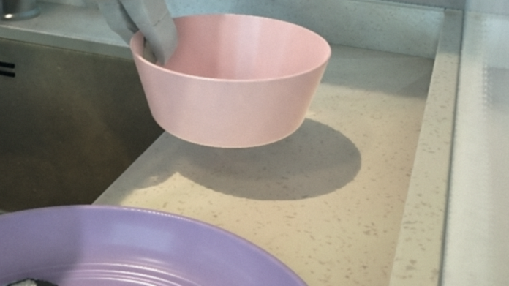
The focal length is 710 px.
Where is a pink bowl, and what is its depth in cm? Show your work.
Position in the image: (224, 95)
Edges: (141, 80), (320, 80)
Span in pixels = 320 - 141 = 179 px
True span ≈ 9.9 cm
Distance from the camera = focal length · true span / span in pixels = 710 · 9.9 / 179 = 39.3 cm
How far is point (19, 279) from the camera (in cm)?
30.2
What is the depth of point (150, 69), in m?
0.382
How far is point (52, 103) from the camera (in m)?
0.681
